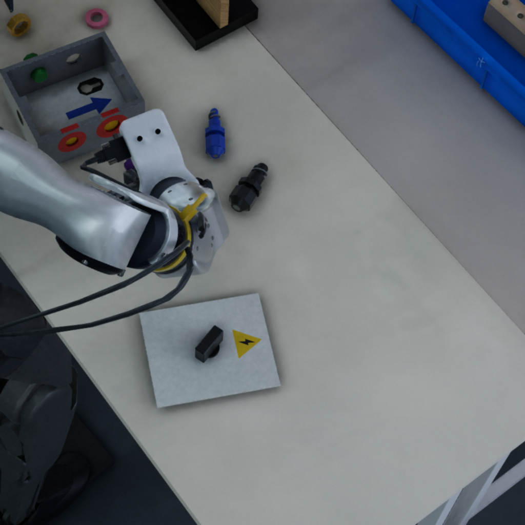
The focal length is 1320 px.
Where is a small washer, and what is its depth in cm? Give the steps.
Location: (99, 11)
Edge pixels: (85, 18), (108, 18)
Size in pixels = 108 − 85 = 23 px
Physical size ≈ 2.7 cm
Distance from the camera = focal length × physical size / size in pixels = 1320 × 2.7 / 23 = 155.0 cm
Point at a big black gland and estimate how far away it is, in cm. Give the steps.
Location: (251, 188)
Edge pixels: (239, 180), (260, 193)
Size in pixels = √((260 − 239)² + (193 − 180)²) = 25 px
Physical size ≈ 2.8 cm
Distance from the camera = focal length × physical size / size in pixels = 1320 × 2.8 / 25 = 147.8 cm
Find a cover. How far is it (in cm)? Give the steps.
Location: (227, 349)
Edge pixels: (148, 360), (269, 338)
Size in pixels = √((269 − 148)² + (360 − 338)²) = 123 px
Physical size ≈ 12.8 cm
Distance from the camera = focal length × physical size / size in pixels = 1320 × 12.8 / 123 = 137.4 cm
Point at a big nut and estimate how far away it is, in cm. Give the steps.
Location: (21, 31)
Edge pixels: (8, 31), (29, 18)
Size in pixels = √((29 − 8)² + (31 − 18)²) = 25 px
Physical size ≈ 2.9 cm
Distance from the camera = focal length × physical size / size in pixels = 1320 × 2.9 / 25 = 153.1 cm
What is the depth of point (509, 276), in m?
1.448
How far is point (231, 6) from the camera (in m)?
1.578
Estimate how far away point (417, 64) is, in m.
1.578
